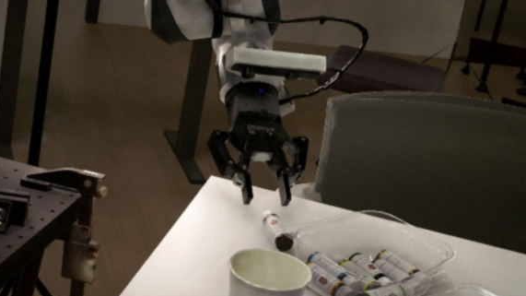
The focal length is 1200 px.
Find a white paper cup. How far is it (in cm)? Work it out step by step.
Position in the image: (276, 280)
Edges: (228, 289), (304, 291)
Span in pixels = √((304 − 228)² + (291 − 289)²) = 76 px
Physical span ≈ 7.7 cm
Depth = focal length × physical span / span in pixels = 1200 × 7.7 / 76 = 121.6 cm
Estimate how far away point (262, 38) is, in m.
1.673
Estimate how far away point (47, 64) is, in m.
2.266
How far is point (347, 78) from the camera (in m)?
3.492
